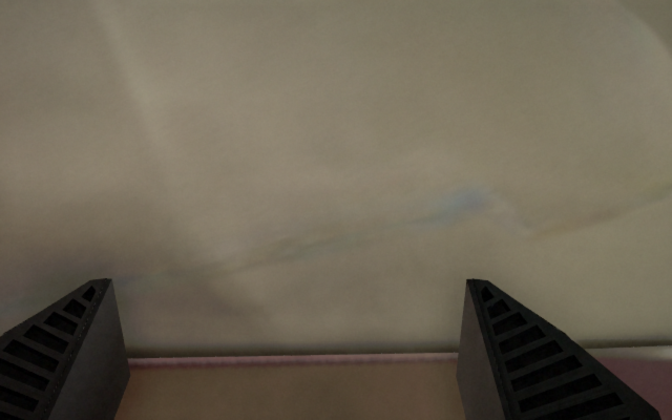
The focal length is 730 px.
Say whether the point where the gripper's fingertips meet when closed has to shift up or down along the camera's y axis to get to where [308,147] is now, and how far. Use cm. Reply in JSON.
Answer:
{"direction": "up", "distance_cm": 3.7}

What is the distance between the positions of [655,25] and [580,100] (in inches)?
1.05

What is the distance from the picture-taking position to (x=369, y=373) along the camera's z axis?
18.0 centimetres

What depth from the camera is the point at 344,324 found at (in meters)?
0.184

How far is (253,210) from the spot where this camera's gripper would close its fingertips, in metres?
0.030

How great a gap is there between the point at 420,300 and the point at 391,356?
0.016 meters

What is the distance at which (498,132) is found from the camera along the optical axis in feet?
0.604

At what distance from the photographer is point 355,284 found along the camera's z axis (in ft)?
0.604

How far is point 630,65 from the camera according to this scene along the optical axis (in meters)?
0.184

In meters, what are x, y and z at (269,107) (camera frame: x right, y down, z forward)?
(-0.017, -0.026, 0.184)

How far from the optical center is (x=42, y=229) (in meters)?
0.184

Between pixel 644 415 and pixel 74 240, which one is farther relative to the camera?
pixel 74 240

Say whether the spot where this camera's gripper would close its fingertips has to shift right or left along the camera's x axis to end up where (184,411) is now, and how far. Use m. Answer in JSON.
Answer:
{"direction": "left", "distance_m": 0.028}

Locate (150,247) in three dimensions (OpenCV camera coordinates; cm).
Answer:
(-4.7, 0.9, 18.4)

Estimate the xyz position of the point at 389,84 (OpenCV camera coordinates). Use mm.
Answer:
(13, -32, 184)

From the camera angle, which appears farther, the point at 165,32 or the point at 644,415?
the point at 165,32

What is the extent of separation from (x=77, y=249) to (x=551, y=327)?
4.57 inches

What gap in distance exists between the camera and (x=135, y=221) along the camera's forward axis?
184 millimetres

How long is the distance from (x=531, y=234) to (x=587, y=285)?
19 millimetres

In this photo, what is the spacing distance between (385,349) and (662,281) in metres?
0.072

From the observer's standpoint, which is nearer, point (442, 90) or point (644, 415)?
point (644, 415)

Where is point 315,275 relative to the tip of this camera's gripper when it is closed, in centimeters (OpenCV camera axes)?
(0.4, -0.5, 1.8)

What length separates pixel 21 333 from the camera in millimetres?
137

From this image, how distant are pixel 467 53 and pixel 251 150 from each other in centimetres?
6.0

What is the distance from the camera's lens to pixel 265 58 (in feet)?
0.604
